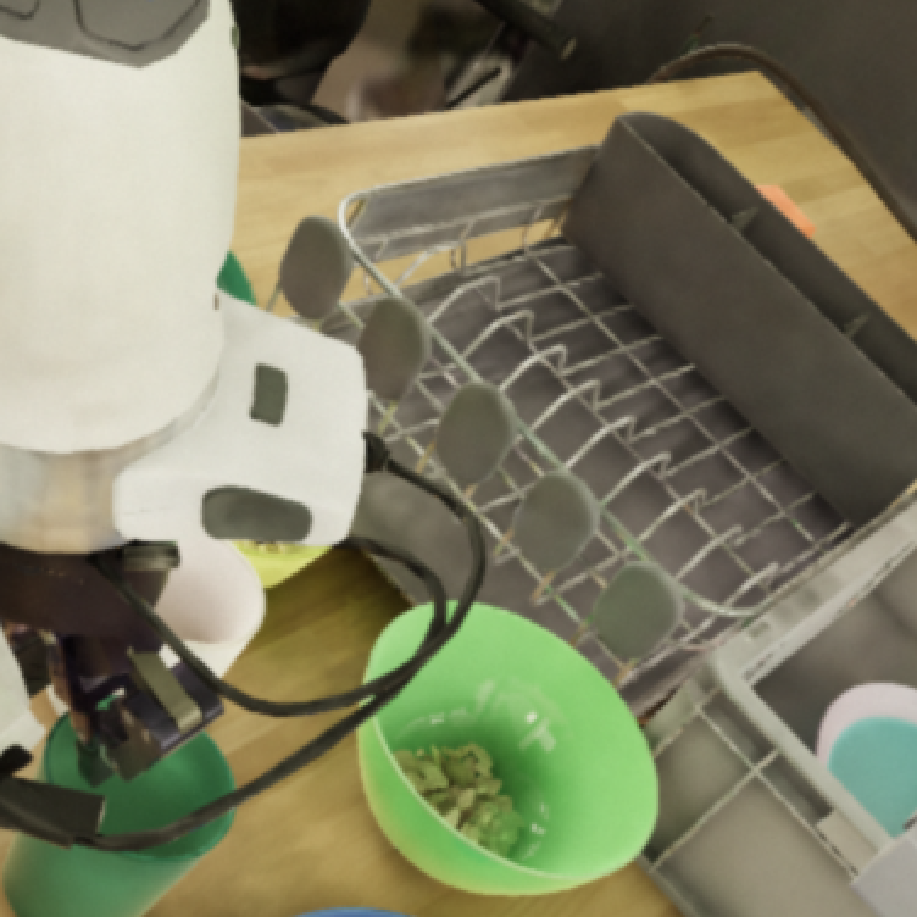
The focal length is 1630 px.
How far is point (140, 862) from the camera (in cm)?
59.2
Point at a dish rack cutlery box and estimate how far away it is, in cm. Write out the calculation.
Pixel: (786, 301)
Opposite edges: (697, 368), (819, 246)
Size in the image = √((819 − 697)² + (368 − 246)²) = 173 px
Real size ≈ 11.0 cm
Depth = focal length × real size / size in the image = 1630 × 11.0 / 173 = 103.6 cm
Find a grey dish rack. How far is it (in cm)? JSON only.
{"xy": [567, 508], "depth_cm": 79.9}
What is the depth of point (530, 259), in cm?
111.2
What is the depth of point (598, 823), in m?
0.80
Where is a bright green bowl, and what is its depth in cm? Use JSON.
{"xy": [510, 679], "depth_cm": 83.1}
